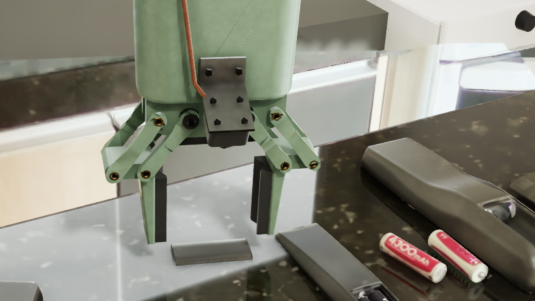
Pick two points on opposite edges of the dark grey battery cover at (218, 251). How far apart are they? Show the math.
Physical size ≈ 5.3 cm
Endpoints: (174, 254), (250, 249)
Size in the image = √((250 − 174)² + (254 − 249)²) = 76 px
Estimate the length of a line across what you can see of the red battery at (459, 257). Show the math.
Physical size ≈ 5.2 cm
Endpoints: (430, 234), (484, 278)
Size in the image = √((484 − 430)² + (278 − 234)²) = 70 px
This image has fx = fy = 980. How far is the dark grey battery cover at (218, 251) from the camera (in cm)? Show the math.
Depth = focal length × physical size / size in the image = 980 × 5.3 / 76 = 68.3 cm
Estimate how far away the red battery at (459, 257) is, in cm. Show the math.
Depth = focal length × physical size / size in the image = 980 × 5.2 / 70 = 72.8 cm
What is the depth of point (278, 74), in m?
0.596
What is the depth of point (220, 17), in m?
0.565
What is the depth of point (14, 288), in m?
0.609
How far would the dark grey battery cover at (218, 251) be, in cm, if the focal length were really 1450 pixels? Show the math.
Depth = focal length × physical size / size in the image = 1450 × 5.3 / 76 = 101.1 cm
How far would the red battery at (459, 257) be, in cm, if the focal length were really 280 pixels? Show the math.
Depth = focal length × physical size / size in the image = 280 × 5.2 / 70 = 20.8 cm
